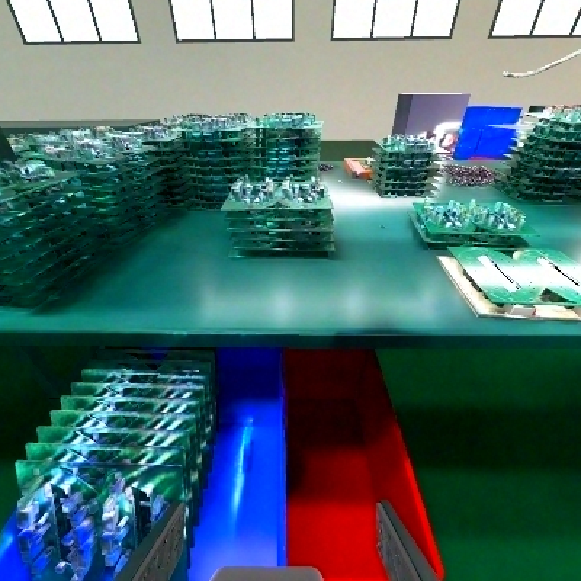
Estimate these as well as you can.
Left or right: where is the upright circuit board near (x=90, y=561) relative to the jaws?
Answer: left
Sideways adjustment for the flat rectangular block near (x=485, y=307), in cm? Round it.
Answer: 27 centimetres to the right
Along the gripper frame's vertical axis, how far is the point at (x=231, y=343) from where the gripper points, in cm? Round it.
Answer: 8 centimetres up
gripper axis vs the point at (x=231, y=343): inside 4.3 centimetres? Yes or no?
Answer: no
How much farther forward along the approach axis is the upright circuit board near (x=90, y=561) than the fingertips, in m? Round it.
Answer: approximately 0.19 metres
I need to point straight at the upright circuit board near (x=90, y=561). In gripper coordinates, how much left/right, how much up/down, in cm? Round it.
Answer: 21 centimetres to the left, 15 centimetres down
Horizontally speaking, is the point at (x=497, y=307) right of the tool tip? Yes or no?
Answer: yes
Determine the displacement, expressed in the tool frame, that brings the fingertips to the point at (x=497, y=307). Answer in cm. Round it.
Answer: 28 centimetres to the right, 13 centimetres up, 22 centimetres forward
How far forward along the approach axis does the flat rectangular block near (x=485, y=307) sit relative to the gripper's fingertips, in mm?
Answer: approximately 220 millimetres
